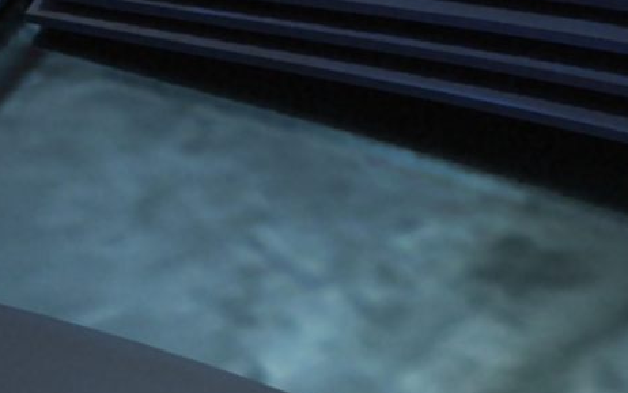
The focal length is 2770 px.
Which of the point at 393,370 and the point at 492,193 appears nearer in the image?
the point at 393,370

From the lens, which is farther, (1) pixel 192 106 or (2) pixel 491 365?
(1) pixel 192 106

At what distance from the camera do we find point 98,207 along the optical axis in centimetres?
39.1

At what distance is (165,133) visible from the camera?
40.4cm

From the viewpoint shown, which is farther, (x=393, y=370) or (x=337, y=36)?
(x=337, y=36)

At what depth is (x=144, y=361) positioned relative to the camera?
1.109 feet

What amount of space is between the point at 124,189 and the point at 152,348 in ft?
0.19

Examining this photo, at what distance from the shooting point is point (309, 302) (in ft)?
1.26

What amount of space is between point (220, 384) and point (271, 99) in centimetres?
8.2

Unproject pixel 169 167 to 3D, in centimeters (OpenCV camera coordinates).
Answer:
(-2.1, -0.4, 39.9)

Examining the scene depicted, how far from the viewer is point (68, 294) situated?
0.38 m

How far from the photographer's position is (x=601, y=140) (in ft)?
1.36

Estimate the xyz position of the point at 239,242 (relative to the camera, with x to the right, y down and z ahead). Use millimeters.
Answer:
(-10, 6, 390)

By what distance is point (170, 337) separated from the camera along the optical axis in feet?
1.23

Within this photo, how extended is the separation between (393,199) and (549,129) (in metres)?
0.03

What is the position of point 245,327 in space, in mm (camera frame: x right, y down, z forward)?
(-9, 18, 378)

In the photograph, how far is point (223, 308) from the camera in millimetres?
380

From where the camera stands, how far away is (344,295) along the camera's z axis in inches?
15.15

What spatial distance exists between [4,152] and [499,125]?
7.5cm

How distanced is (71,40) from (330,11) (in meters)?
0.04
